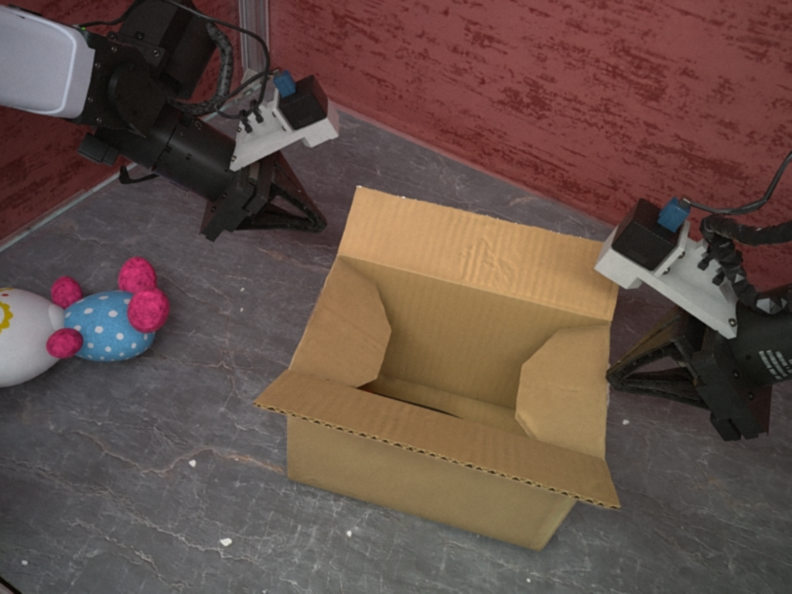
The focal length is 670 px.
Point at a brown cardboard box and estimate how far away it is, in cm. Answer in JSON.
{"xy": [481, 326], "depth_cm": 58.8}
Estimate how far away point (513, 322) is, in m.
0.575
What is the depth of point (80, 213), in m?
0.794
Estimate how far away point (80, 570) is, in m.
0.529
